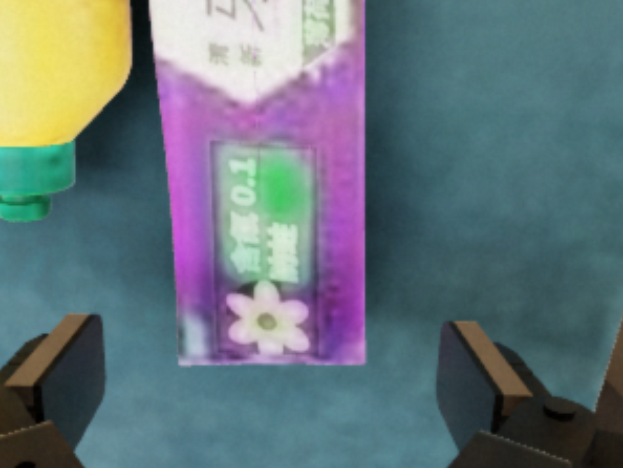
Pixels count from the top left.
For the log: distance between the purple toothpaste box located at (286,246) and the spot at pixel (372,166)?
about 2.0 inches

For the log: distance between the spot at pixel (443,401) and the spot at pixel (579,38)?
about 4.7 inches

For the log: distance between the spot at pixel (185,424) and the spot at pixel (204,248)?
about 3.6 inches

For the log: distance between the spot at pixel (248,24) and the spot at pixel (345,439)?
about 5.9 inches

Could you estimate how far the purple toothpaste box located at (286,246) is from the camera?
about 6.6 inches

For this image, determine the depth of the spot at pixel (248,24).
about 6.0 inches

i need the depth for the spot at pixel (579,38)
about 7.6 inches

